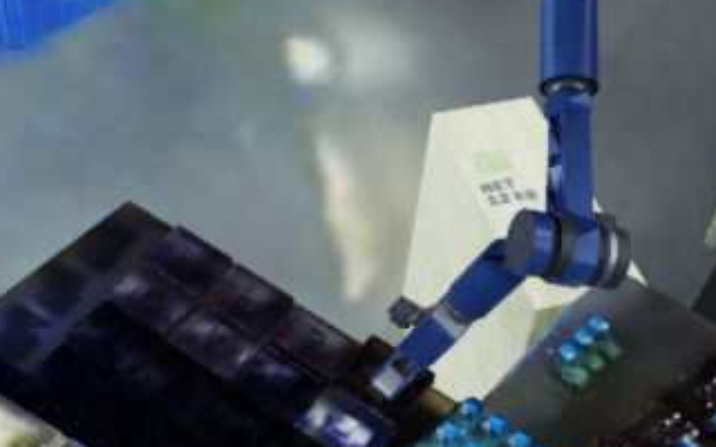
Prompt: Which one is more distant from the lens: the spot at (517, 235) or the shell at (283, 383)? Use a full sentence.
Response: Out of the spot at (517, 235) and the shell at (283, 383), the one further from the camera is the shell at (283, 383).

Prompt: How far into the scene is the spot at (638, 220), counting from the camera? Use a full sentence.
Response: The spot at (638, 220) has a depth from the camera of 9 feet.

Prompt: How far are the shell at (283, 383) and the spot at (609, 146) from each other? Use a full sentence.
Response: In the real scene, the shell at (283, 383) and the spot at (609, 146) are separated by 5 feet, point to point.

Prompt: How far does the spot at (81, 369) lie from the point of view of this shot? Use a full sentence.
Response: The spot at (81, 369) lies at roughly 4 feet from the camera.

Prompt: How much is the distance from the spot at (267, 148) to the spot at (638, 220)? Use a full sentence.
Response: The direct distance between the spot at (267, 148) and the spot at (638, 220) works out to 3 feet.

Prompt: Judging from the image, how far is the spot at (81, 369) from the spot at (517, 235)? Use a full sentence.
Response: The spot at (81, 369) and the spot at (517, 235) are 2 feet apart.

Prompt: In this image, which is closer: the spot at (334, 311) or the spot at (609, 146)? Use a full sentence.
Response: Looking at the spot at (334, 311) and the spot at (609, 146), the camera sits closer to the spot at (334, 311).

